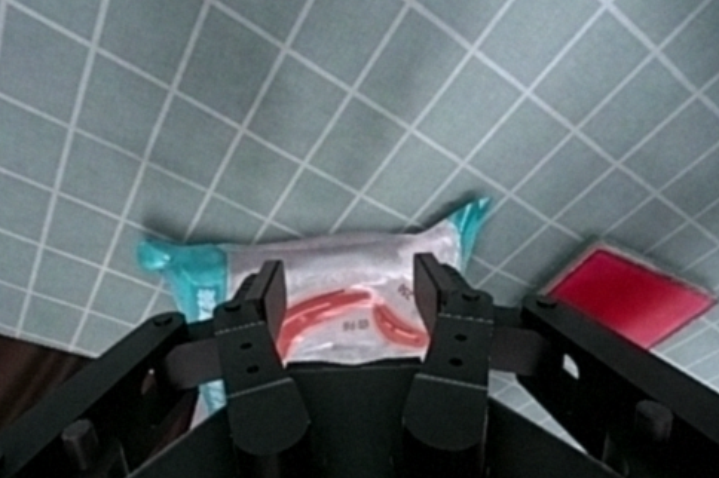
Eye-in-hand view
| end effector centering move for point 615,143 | 0.15 m to the right, then 0.05 m up |
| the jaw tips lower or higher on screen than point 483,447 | higher |
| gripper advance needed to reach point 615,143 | 0.08 m |
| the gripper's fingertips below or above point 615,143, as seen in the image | below |
